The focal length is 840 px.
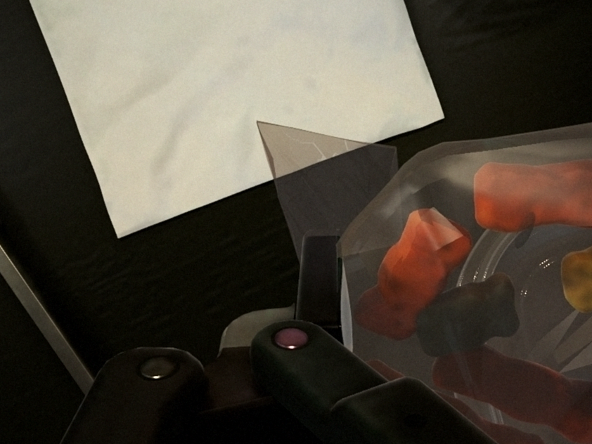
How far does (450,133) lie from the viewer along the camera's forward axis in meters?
0.395

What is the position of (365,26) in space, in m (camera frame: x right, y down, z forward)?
(0.033, -0.092, 0.392)

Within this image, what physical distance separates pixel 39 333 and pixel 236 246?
104 mm

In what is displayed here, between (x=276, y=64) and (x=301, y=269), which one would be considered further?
(x=276, y=64)

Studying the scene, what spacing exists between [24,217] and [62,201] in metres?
0.020

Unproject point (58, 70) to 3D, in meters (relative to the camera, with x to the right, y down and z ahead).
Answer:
(-0.113, -0.072, 0.401)

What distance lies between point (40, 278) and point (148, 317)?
2.18 inches

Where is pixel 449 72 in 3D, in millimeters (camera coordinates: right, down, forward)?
(73, -71, 394)

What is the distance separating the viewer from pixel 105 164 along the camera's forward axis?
0.400 metres

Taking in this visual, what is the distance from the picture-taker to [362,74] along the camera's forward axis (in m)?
0.394

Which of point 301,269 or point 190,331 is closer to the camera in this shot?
point 301,269

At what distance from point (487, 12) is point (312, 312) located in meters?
0.301

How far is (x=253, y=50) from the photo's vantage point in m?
0.397

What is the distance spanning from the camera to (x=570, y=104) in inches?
15.42

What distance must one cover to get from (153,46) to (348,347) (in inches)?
11.62

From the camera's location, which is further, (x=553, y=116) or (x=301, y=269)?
(x=553, y=116)

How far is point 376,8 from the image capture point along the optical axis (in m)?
0.391

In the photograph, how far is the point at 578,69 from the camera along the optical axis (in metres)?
0.391

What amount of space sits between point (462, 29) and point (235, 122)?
117 millimetres

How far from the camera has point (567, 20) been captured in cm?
39.1

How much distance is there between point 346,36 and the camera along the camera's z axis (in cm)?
39.4
